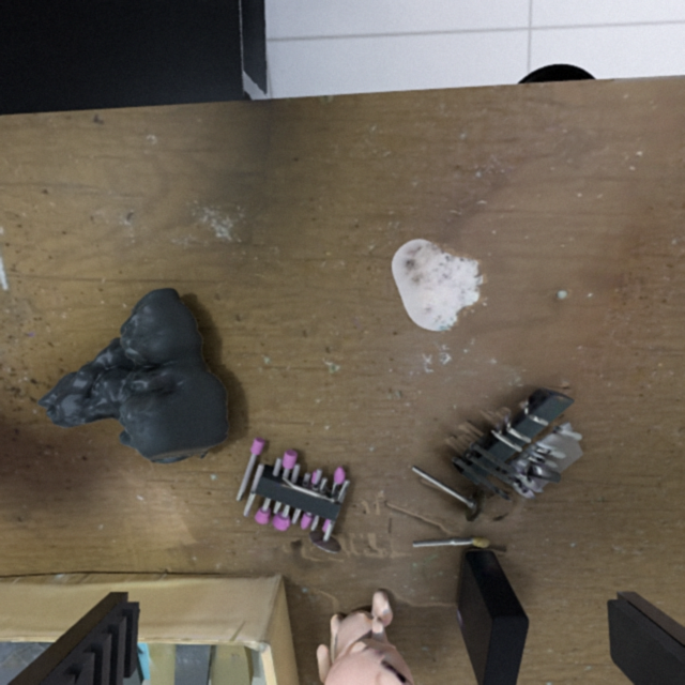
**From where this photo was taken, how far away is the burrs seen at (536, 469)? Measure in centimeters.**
18.4

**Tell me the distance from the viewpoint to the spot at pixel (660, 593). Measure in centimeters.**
21.9

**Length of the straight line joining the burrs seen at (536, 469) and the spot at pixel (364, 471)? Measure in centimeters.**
9.3

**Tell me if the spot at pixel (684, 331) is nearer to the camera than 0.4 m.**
Yes

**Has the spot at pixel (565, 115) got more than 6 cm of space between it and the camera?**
Yes

